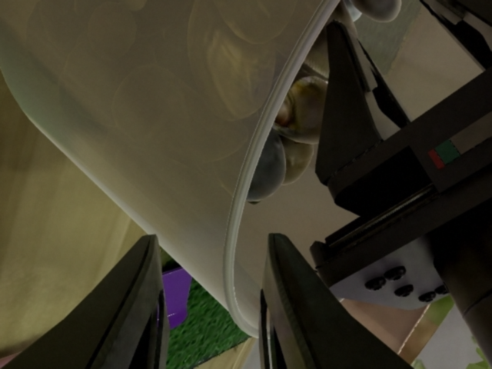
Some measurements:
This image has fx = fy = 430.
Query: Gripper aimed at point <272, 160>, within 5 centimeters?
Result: yep
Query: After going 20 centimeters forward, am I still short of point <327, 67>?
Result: nope
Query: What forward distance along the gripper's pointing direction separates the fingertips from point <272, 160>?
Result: About 8.9 centimeters, forward only.
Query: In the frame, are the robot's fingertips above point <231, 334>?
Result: Yep.
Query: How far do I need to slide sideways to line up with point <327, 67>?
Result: 5.1 centimeters to the right to line up with point <327, 67>.
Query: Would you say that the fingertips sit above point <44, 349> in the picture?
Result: Yep.
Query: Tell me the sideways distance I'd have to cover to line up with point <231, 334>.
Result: Approximately 0.4 centimeters to the right.
